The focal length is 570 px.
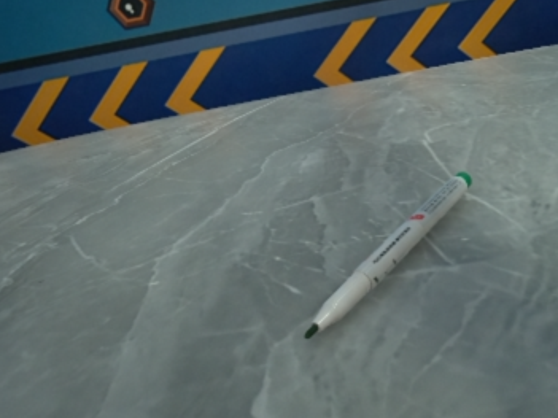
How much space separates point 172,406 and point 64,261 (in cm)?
14.5

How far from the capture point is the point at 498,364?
0.169 m

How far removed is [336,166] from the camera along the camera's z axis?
0.351 m

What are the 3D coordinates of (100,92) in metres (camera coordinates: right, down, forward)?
(-0.189, -0.125, 0.632)

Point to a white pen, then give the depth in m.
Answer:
(385,250), 0.227 m

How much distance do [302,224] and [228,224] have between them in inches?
1.67

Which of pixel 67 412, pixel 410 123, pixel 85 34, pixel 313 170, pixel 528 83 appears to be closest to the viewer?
pixel 67 412

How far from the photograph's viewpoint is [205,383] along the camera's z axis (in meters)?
0.192

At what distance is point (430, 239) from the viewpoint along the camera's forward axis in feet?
0.805

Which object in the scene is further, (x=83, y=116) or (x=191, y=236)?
(x=83, y=116)

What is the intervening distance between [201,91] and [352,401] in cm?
51.2

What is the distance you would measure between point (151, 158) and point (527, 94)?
289 millimetres

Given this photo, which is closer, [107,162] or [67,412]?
[67,412]

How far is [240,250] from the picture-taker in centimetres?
27.3

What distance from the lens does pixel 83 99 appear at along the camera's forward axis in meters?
0.634

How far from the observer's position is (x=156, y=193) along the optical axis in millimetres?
371

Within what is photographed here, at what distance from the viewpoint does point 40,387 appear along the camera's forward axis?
0.211 metres

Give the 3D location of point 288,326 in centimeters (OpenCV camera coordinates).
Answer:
(0.4, 4.3, 21.0)
